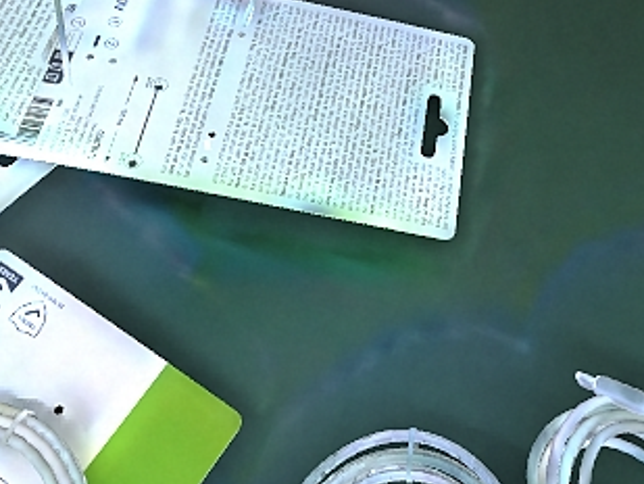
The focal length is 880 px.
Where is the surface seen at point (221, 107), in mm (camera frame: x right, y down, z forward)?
(-38, -52, 339)

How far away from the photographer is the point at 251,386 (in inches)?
12.03

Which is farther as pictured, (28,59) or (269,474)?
(28,59)

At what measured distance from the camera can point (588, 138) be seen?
1.164 ft

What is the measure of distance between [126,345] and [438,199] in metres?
0.123

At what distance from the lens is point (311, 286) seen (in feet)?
1.059

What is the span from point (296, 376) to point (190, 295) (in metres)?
0.049

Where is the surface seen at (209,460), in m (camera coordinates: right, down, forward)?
(-0.035, 0.068, 0.286)

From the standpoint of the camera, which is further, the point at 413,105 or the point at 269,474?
the point at 413,105

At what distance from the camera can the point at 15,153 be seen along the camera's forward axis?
12.76 inches

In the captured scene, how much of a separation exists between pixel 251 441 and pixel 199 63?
147mm

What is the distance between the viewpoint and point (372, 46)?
362mm

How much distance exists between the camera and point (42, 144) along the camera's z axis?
32.6 centimetres

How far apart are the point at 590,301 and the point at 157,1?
0.210 metres

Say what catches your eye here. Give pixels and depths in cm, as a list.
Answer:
- packaging card (169, 69): 34.6 cm

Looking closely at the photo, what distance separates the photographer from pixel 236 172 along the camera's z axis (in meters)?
0.327

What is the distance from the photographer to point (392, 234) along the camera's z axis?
1.093 ft
